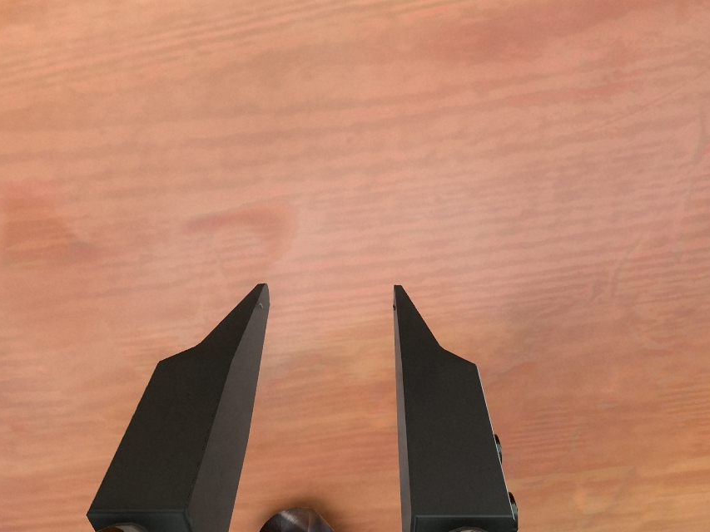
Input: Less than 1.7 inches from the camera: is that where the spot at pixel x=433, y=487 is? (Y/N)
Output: N
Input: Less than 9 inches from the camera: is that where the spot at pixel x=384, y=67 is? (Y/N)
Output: Y
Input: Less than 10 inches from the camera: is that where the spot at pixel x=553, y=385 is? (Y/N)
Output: Y
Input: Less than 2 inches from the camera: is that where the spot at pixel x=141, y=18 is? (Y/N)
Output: N
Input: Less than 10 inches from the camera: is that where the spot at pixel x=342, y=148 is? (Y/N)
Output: Y
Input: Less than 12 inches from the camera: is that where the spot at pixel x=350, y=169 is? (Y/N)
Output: Y
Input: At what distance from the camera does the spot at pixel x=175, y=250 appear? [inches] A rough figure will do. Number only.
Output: 6
